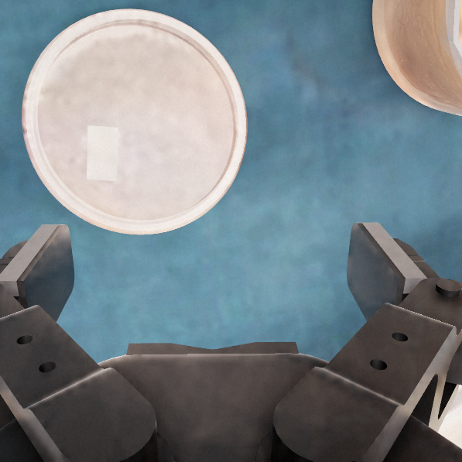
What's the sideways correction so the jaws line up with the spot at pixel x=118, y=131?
left by 1.4in
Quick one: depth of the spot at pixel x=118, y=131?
7.3in
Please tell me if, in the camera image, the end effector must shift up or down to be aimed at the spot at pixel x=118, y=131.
up
